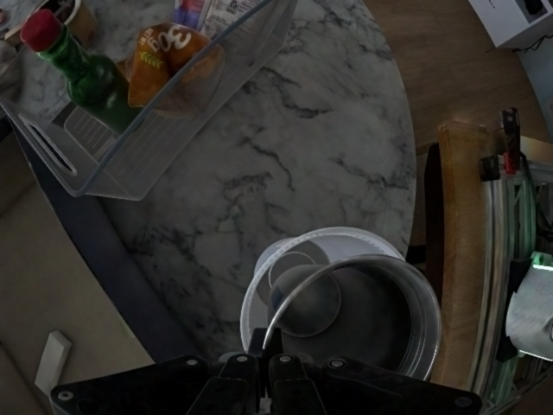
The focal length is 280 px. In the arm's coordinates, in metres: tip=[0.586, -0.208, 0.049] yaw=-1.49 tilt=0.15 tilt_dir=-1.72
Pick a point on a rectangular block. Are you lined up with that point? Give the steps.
Rectangular block: at (52, 367)
Spot straight below the gripper: (253, 289)
Offset right in the picture: about -0.246 m
Offset up in the picture: about -0.115 m
Picture right, in the arm's axes = (cos(yaw), sin(yaw)) = (cos(-1.49), sin(-1.49)) = (0.081, -0.997)
Picture up, in the arm's axes = (-sin(yaw), cos(yaw)) = (0.997, 0.081)
Move = offset right * picture right + offset up * picture up = -0.246 * (0.081, -0.997) + (-0.115) * (0.997, 0.081) = (-0.135, 0.236) m
Target = tip + move = (0.586, -0.208) + (-0.135, 0.236) = (0.451, 0.028) m
Distance to move = sqrt((-0.135)^2 + 0.236^2) = 0.272 m
Lined up (within 0.02 m)? 0.272 >= 0.02, so no
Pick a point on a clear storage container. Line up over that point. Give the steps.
Clear storage container: at (175, 121)
Spot straight below the gripper: (253, 289)
Offset right in the picture: about -0.067 m
Offset up in the picture: about 0.144 m
Picture right, in the arm's axes = (cos(yaw), sin(yaw)) = (cos(-1.49), sin(-1.49)) = (0.081, -0.997)
Picture up, in the arm's axes = (-sin(yaw), cos(yaw)) = (0.997, 0.081)
Move = offset right * picture right + offset up * picture up = -0.067 * (0.081, -0.997) + 0.144 * (0.997, 0.081) = (0.138, 0.078) m
Target = tip + move = (0.586, -0.208) + (0.138, 0.078) = (0.724, -0.130) m
Distance to move = sqrt(0.138^2 + 0.078^2) = 0.159 m
Lined up already (within 0.02 m)? 0.159 >= 0.02, so no
